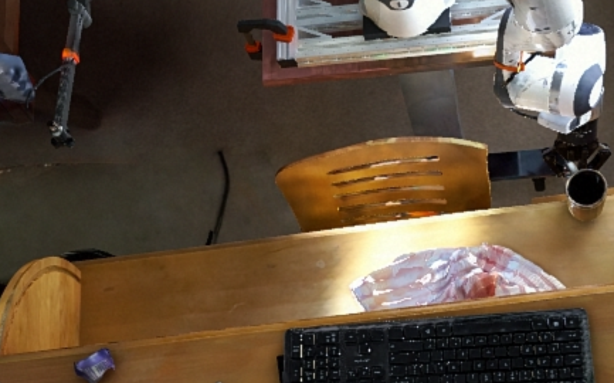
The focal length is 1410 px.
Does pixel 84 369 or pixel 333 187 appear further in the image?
pixel 333 187

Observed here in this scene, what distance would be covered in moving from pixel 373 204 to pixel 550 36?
653 mm

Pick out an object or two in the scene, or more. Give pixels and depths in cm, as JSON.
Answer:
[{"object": "black keyboard", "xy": [504, 370], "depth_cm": 200.9}]

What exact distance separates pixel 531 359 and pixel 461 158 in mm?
694

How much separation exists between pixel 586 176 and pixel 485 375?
0.627 meters

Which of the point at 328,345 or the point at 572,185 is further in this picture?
the point at 572,185

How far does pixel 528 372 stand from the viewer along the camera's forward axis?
1.997 metres

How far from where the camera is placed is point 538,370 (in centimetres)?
199.5

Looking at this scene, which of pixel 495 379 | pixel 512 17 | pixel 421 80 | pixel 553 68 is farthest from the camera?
pixel 421 80

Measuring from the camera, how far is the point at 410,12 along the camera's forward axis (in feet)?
8.738

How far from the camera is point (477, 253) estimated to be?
2536 mm

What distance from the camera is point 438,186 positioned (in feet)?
8.912

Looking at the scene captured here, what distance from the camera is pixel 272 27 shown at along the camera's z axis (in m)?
2.770

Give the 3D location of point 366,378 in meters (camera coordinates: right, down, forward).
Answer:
(0.086, 0.270, 2.042)

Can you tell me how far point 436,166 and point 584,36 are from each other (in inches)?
15.27

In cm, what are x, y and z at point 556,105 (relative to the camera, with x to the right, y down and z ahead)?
(43.3, -14.9, 244.1)

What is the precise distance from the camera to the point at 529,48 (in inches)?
90.62

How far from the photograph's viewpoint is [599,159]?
8.677ft
